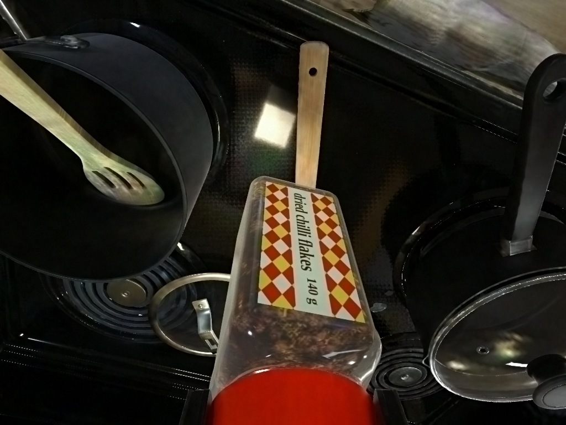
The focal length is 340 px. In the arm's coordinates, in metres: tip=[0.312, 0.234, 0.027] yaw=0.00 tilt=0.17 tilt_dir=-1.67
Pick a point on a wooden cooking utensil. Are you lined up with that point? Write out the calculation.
Wooden cooking utensil: at (310, 146)
Spot straight below the gripper: (291, 365)
Gap right in the picture ≈ 0.020 m
Gap up in the picture ≈ -0.007 m (measured parallel to the ground, though from here the point appears above the landing spot)
Picture right, in the arm's axes = (cos(yaw), sin(yaw)) = (cos(0.00), sin(0.00)) = (1.000, 0.000)
Picture up, in the arm's axes = (-sin(yaw), cos(yaw)) = (0.000, 1.000)
Move = gap right × picture right + gap up × picture up = 0.020 × (1.000, 0.000) + (-0.007) × (0.000, 1.000) = (0.020, -0.007) m
Goal = tip + move = (0.312, 0.234) + (0.020, -0.007) = (0.332, 0.227) m
Length of the move = √(0.020² + (-0.007)²) = 0.021 m
Lined up (within 0.02 m)? 0.021 ≥ 0.02, so no
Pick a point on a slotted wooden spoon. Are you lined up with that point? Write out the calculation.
Slotted wooden spoon: at (103, 158)
Spot straight below the gripper: (291, 365)
Gap right in the picture ≈ -0.152 m
Gap up in the picture ≈ 0.006 m
Picture right, in the arm's axes = (cos(yaw), sin(yaw)) = (cos(0.00), sin(0.00)) = (1.000, 0.000)
Picture up, in the arm's axes = (-sin(yaw), cos(yaw)) = (0.000, 1.000)
Move = gap right × picture right + gap up × picture up = -0.152 × (1.000, 0.000) + 0.006 × (0.000, 1.000) = (-0.152, 0.006) m
Goal = tip + move = (0.312, 0.234) + (-0.152, 0.006) = (0.160, 0.240) m
Length of the move = √((-0.152)² + 0.006²) = 0.152 m
Lined up (within 0.02 m)? 0.152 ≥ 0.02, so no
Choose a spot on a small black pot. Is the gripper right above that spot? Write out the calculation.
Small black pot: at (446, 267)
Spot straight below the gripper: (291, 365)
Gap right in the picture ≈ 0.166 m
Gap up in the picture ≈ -0.121 m (measured parallel to the ground, though from here the point appears above the landing spot)
Picture right, in the arm's axes = (cos(yaw), sin(yaw)) = (cos(0.00), sin(0.00)) = (1.000, 0.000)
Picture up, in the arm's axes = (-sin(yaw), cos(yaw)) = (0.000, 1.000)
Move = gap right × picture right + gap up × picture up = 0.166 × (1.000, 0.000) + (-0.121) × (0.000, 1.000) = (0.166, -0.121) m
Goal = tip + move = (0.312, 0.234) + (0.166, -0.121) = (0.478, 0.113) m
Length of the move = √(0.166² + (-0.121)²) = 0.205 m
Lined up (within 0.02 m)? 0.205 ≥ 0.02, so no
